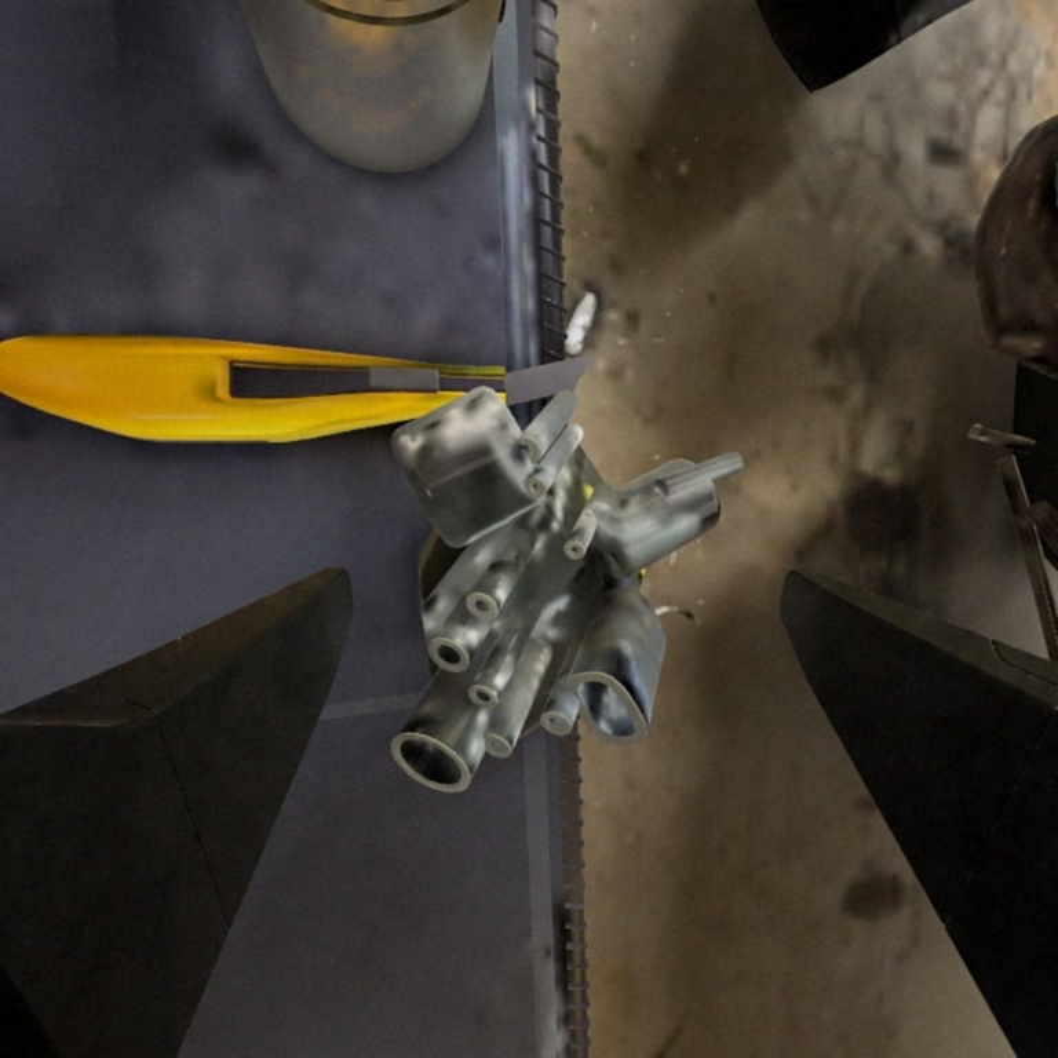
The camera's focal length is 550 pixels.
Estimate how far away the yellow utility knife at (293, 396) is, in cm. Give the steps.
Physical size ≈ 2.3 cm
Endpoints: (292, 440), (296, 348)
Size in the image = √((296 − 292)² + (440 − 348)²) = 92 px
Depth = focal length × physical size / size in the image = 550 × 2.3 / 92 = 13.8 cm
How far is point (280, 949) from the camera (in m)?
0.164
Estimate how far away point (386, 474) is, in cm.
15.7
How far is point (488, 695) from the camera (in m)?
0.097
